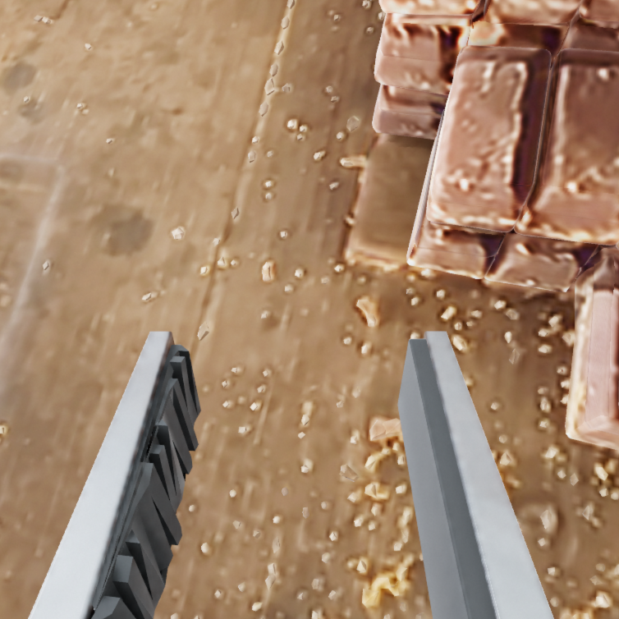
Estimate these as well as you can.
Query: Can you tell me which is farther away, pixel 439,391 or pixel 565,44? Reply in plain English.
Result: My answer is pixel 565,44.
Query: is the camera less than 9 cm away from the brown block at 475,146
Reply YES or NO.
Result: NO
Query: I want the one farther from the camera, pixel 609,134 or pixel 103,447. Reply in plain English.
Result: Pixel 609,134, it's more distant.
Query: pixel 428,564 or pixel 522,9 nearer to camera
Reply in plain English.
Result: Pretty sure it's pixel 428,564.
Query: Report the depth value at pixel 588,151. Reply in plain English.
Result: That's 15 cm.
